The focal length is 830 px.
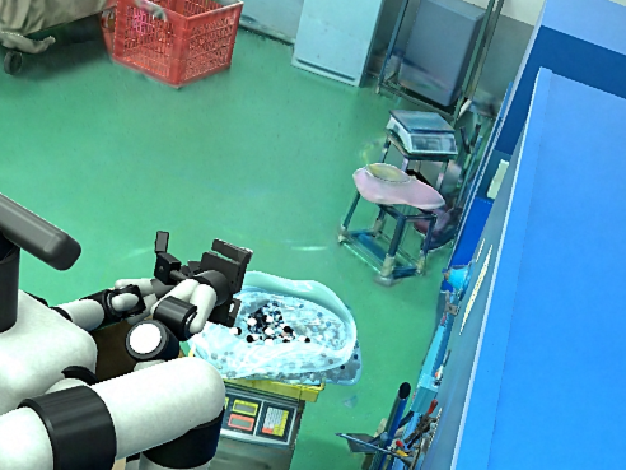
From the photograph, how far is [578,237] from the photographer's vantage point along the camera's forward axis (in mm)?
1643

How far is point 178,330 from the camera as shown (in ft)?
4.080

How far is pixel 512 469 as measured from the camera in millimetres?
1020

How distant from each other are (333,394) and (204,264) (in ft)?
5.669

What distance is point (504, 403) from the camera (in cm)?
113.2

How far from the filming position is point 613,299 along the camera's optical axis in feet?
4.778

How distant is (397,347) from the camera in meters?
3.311

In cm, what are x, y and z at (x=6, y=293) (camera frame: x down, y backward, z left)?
(6.0, -86.9, 30.1)

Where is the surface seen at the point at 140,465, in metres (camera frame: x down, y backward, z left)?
(0.264, -0.965, 0.195)

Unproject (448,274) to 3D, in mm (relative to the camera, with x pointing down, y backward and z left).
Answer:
(127, -2651, -439)

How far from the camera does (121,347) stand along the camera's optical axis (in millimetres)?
2338

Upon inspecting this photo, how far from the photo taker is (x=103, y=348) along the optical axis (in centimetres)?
236.7

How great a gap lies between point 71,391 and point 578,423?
680mm

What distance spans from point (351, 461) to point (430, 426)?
0.958 meters

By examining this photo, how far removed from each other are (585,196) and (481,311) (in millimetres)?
379

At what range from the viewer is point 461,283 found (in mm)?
2626

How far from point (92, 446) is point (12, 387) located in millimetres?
103
